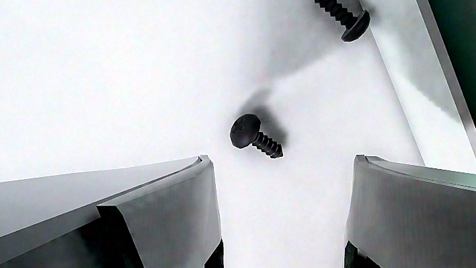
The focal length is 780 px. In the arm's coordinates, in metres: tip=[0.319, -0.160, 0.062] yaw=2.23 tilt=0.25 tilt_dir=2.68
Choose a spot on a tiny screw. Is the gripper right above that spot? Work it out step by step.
Tiny screw: at (251, 133)
Going straight down, the gripper lands at: (232, 149)
Offset right in the image: about 0.001 m
Offset up in the image: about 0.004 m
Image right, in the arm's axes = (cos(yaw), sin(yaw)) = (cos(2.23), sin(2.23)) = (-0.612, 0.790)
Image up, in the arm's axes = (-sin(yaw), cos(yaw)) = (-0.790, -0.612)
Move = offset right * image right + offset up * image up = 0.001 * (-0.612, 0.790) + 0.004 * (-0.790, -0.612) = (-0.004, -0.002) m
Target = tip + move = (0.319, -0.160) + (-0.004, -0.002) = (0.315, -0.162) m
Distance to move = sqrt((-0.004)^2 + (-0.002)^2) = 0.004 m
Lined up (within 0.02 m)? 0.004 < 0.02, so yes
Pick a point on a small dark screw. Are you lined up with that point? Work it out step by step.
Small dark screw: at (351, 32)
Going straight down, the gripper lands at: (232, 149)
Offset right in the image: about 0.015 m
Offset up in the image: about 0.018 m
Image right, in the arm's axes = (cos(yaw), sin(yaw)) = (cos(2.23), sin(2.23)) = (-0.612, 0.790)
Image up, in the arm's axes = (-sin(yaw), cos(yaw)) = (-0.790, -0.612)
Move = offset right * image right + offset up * image up = 0.015 * (-0.612, 0.790) + 0.018 * (-0.790, -0.612) = (-0.023, 0.001) m
Target = tip + move = (0.319, -0.160) + (-0.023, 0.001) = (0.296, -0.159) m
Distance to move = sqrt((-0.023)^2 + 0.001^2) = 0.023 m
Lined up (within 0.02 m)? 0.023 >= 0.02, so no
